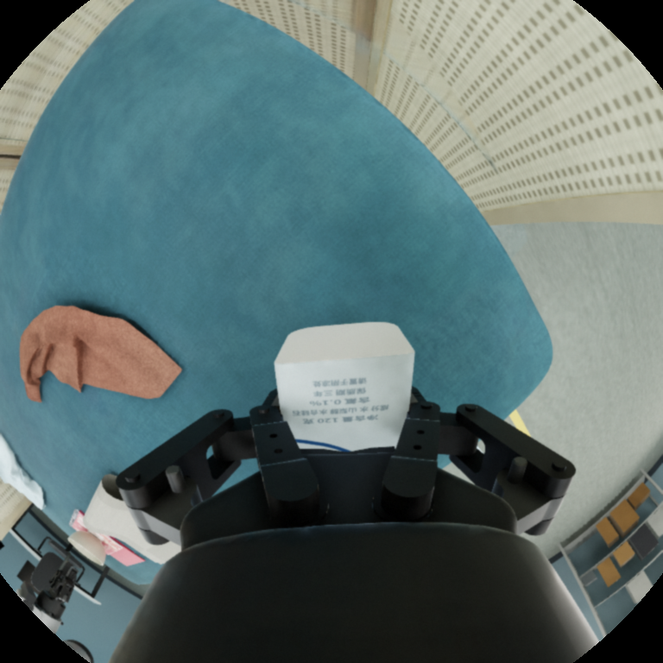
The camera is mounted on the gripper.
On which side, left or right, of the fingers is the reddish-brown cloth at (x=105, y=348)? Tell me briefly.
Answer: The answer is left.
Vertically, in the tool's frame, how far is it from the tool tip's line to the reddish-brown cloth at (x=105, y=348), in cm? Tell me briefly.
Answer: That's 0.5 centimeters up, gripper frame.
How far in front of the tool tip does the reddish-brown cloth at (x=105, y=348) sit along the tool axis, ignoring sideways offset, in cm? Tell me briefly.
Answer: Approx. 7.8 centimeters.
